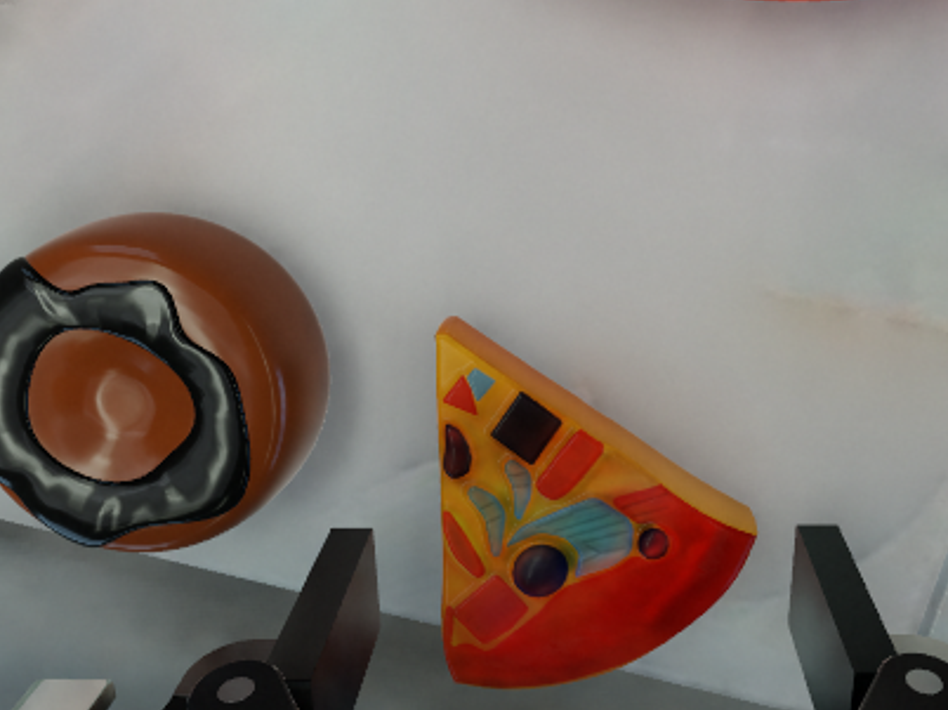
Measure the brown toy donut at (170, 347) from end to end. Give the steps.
Actual size ≈ 5.9 cm
Edge pixels: (17, 504), (268, 253)
Size in the image = √((268 − 17)² + (504 − 253)²) = 355 px
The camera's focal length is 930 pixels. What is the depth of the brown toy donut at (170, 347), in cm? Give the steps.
Depth = focal length × actual size ÷ size in the image = 930 × 5.9 ÷ 355 = 15.5 cm
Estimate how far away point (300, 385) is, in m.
0.161
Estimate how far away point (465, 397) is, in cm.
16.6
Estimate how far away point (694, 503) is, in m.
0.169
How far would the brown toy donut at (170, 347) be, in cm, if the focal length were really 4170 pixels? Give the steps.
Depth = focal length × actual size ÷ size in the image = 4170 × 5.9 ÷ 355 = 69.3 cm
